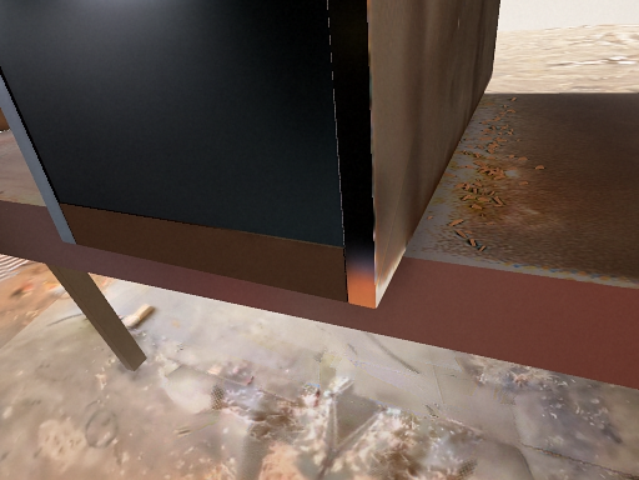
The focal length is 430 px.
Is point <434, 191> more distant from the camera than 4 in?
1. Yes 2. No
Answer: 1
I want the one farther from the camera, point <59, 85> or point <437, 136>.
1. point <59, 85> 2. point <437, 136>
Answer: 2
Quick one: depth of point <141, 143>?
1. 12.2 in 2. 6.4 in
Answer: 2
Find out if point <574, 115> is farther than 22 in from the camera
1. No 2. Yes
Answer: 1
